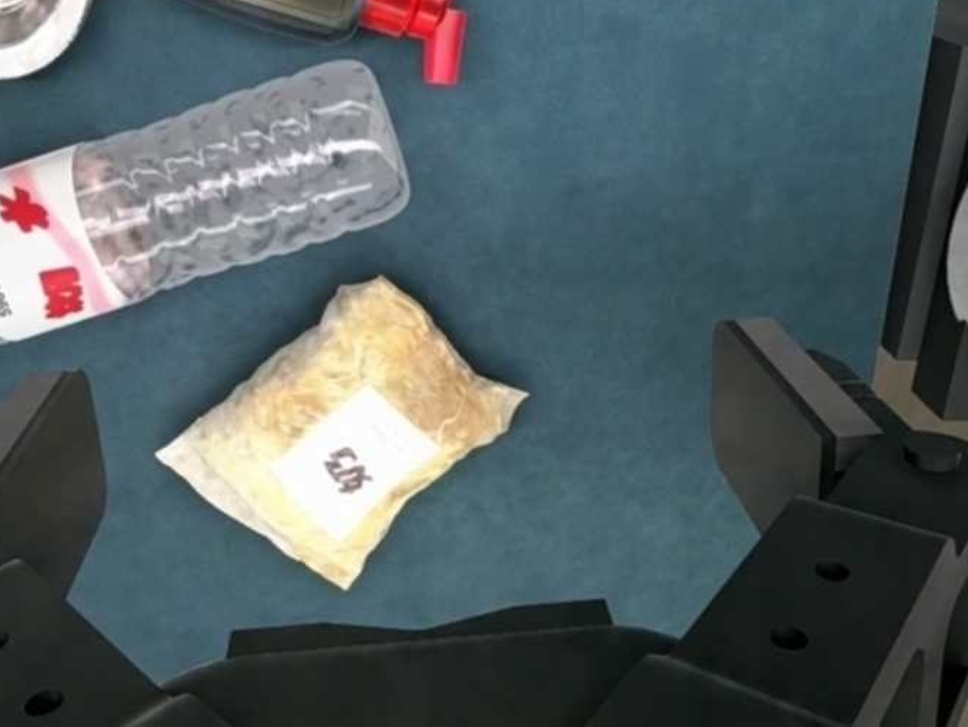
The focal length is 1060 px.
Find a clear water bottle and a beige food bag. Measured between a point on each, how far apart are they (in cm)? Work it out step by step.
Clear water bottle: pixel (198, 162), depth ~ 35.7 cm
Beige food bag: pixel (374, 345), depth ~ 41.2 cm
Gap across the image ~ 8.7 cm
Depth gap = 41.2 - 35.7 = 5.5 cm
Straight-line distance = sqrt(gap across the image**2 + depth gap**2) = sqrt(8.7**2 + 5.5**2) = 10.3 cm
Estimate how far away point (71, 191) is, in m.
0.360
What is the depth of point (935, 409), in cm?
45.9
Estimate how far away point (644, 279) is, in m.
0.447
